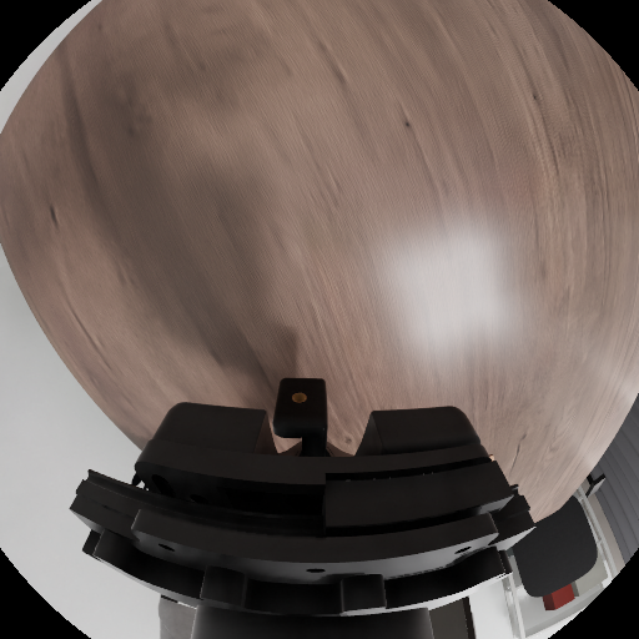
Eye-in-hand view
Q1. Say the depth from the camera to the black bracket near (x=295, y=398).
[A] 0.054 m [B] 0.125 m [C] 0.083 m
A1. B

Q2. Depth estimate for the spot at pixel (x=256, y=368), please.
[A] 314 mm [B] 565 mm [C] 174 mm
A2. C

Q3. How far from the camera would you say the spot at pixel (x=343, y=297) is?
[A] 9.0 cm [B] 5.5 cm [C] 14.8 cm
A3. C

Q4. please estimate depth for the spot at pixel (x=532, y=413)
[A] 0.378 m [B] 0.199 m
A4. B

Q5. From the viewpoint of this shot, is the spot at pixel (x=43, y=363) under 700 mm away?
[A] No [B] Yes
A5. B

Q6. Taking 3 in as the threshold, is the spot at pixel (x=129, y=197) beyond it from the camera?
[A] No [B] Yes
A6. B

